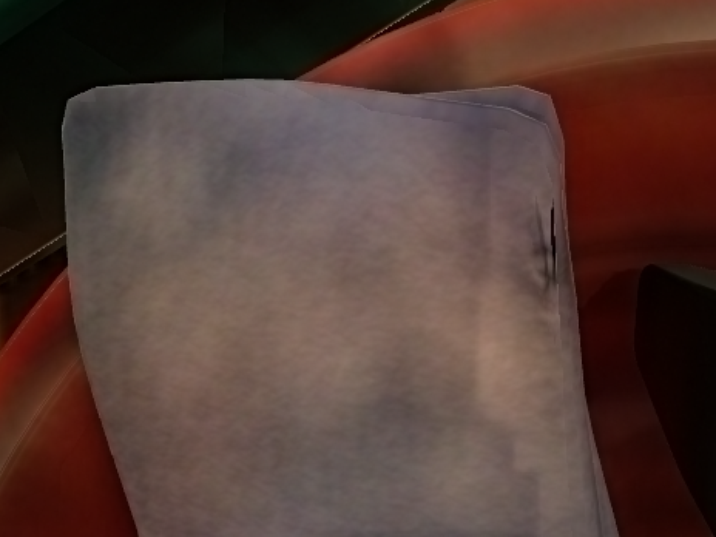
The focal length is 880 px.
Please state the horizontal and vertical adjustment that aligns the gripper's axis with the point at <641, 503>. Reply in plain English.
I'd say 4.7 cm right and 3.3 cm down.

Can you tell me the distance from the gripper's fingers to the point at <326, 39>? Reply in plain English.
It's 6.5 cm.

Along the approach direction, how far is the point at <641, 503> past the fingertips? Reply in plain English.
1.7 cm from the fingertips.

